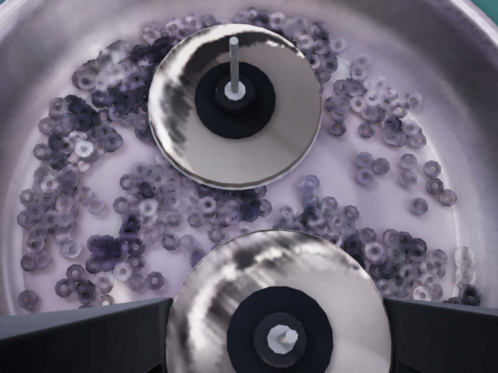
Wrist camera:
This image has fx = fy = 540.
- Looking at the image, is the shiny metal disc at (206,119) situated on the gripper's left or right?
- left
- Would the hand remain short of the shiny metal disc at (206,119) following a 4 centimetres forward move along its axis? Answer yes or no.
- no
